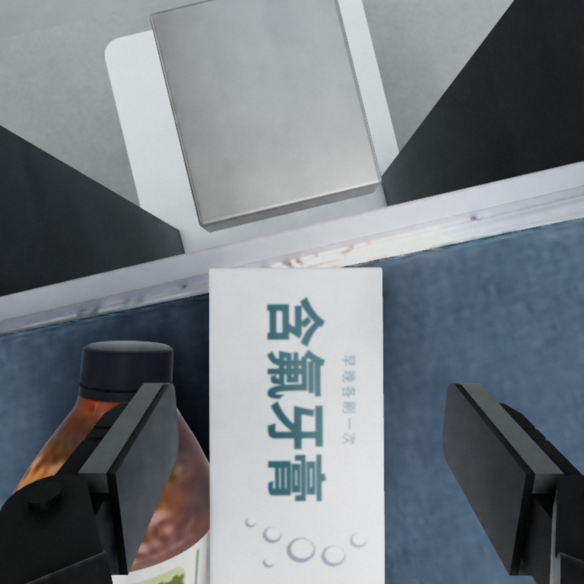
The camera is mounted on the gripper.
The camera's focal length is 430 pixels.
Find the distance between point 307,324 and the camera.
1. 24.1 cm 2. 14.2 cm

2. 14.2 cm

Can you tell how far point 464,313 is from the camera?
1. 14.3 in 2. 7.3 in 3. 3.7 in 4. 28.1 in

2. 7.3 in

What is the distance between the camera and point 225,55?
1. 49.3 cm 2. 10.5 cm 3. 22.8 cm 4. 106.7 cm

3. 22.8 cm

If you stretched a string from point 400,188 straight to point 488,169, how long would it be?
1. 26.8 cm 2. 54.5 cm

1. 26.8 cm

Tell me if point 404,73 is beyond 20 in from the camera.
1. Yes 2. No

1. Yes

